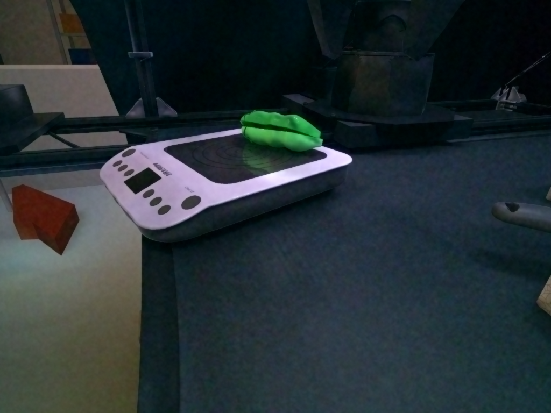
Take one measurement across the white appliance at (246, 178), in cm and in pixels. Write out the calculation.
True span ~ 18.4 cm
Endpoints: (114, 200), (351, 161)
Span in the image = sqrt((351 - 114)**2 + (200 - 161)**2) = 240 px
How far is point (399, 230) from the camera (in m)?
0.227
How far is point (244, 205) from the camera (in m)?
0.206
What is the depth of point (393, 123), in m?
0.364
